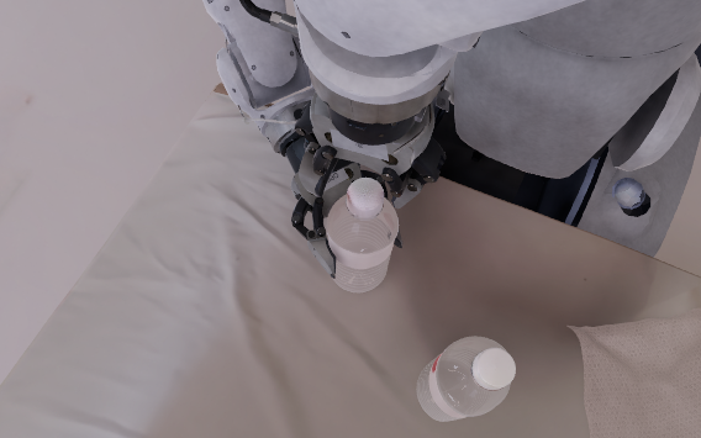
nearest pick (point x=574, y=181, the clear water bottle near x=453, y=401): the clear water bottle near x=453, y=401
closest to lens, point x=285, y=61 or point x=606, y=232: point x=285, y=61
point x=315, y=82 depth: 29.8 centimeters
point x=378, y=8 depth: 19.0 centimeters
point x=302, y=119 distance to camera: 38.5 centimeters
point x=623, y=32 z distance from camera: 43.4 centimeters
